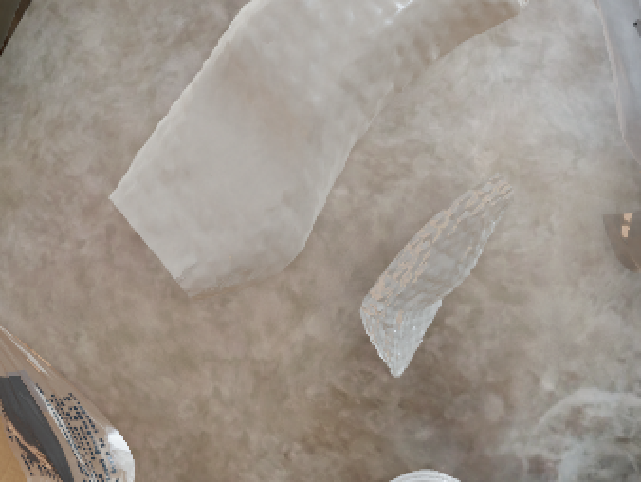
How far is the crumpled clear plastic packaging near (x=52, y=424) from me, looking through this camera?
Estimated at 14.6 inches.
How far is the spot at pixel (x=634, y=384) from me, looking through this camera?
Estimated at 13.9 inches.
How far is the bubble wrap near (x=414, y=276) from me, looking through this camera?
Estimated at 13.2 inches.
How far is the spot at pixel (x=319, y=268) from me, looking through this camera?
Estimated at 14.7 inches.
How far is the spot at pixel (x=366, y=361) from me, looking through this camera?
Estimated at 14.5 inches.
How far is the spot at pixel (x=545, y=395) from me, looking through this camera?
Estimated at 14.1 inches.
